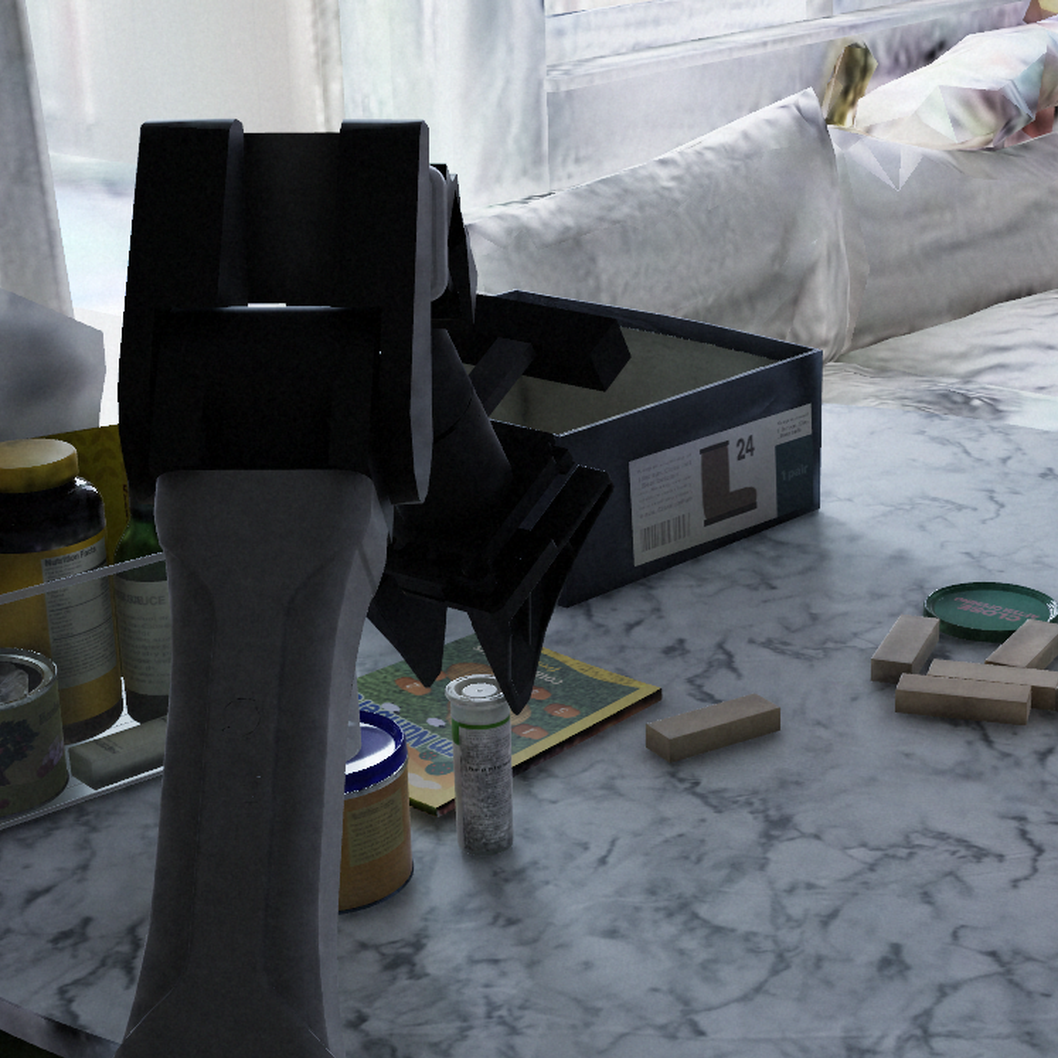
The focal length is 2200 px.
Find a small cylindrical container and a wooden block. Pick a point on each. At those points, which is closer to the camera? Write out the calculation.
Small cylindrical container: at (492, 738), depth ≈ 108.1 cm
Wooden block: at (690, 725), depth ≈ 121.3 cm
Compare the depths: 108.1 < 121.3
Answer: small cylindrical container
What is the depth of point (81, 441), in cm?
125.1
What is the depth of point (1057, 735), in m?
1.234
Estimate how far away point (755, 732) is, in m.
1.230
